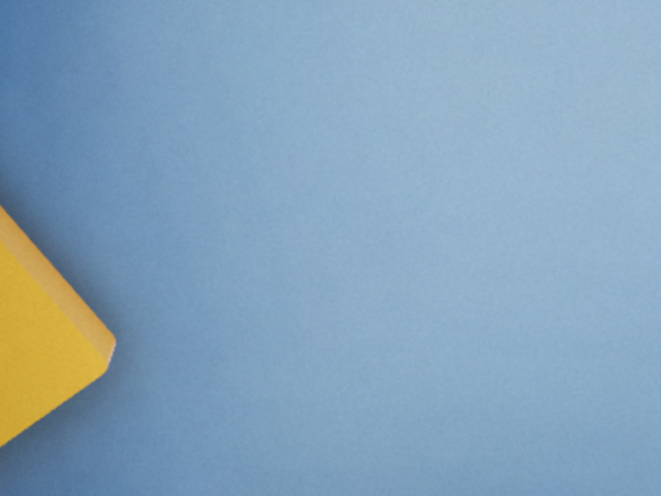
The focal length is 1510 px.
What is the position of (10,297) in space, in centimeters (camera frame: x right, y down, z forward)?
(-2.0, 0.3, 9.2)

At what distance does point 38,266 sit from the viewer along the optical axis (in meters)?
0.09

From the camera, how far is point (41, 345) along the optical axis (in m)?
0.09

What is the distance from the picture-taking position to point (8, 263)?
92 millimetres

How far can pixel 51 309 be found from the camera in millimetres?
93

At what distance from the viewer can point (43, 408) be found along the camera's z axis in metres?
0.10

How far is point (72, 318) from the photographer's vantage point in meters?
0.09

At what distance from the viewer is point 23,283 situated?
0.09 m

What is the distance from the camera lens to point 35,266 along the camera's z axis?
0.09 metres

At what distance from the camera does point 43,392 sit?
0.310 ft
